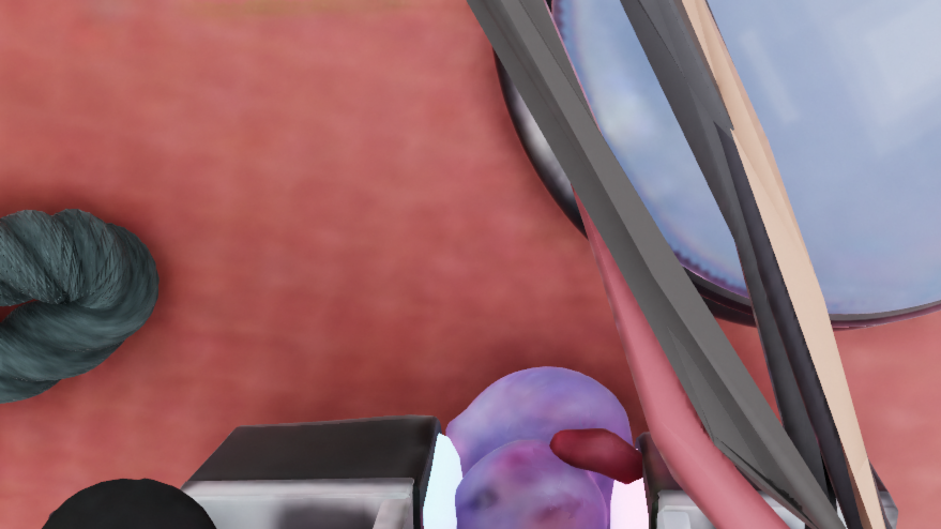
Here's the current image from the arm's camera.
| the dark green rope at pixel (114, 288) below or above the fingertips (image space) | above |
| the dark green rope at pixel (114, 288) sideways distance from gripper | left by 6 cm |
